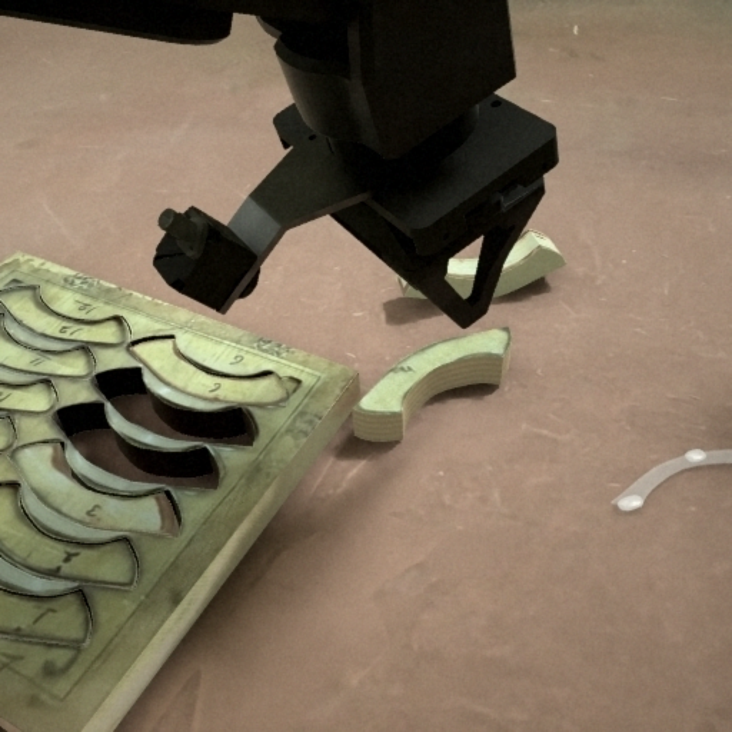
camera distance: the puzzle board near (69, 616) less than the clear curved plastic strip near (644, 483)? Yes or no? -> yes
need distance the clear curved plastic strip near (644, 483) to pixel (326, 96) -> 22.6 centimeters
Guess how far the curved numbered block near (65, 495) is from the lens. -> 35.9 centimeters
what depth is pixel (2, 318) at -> 45.0 centimeters
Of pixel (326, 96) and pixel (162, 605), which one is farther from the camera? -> pixel (162, 605)
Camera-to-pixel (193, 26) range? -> 21.7 centimeters
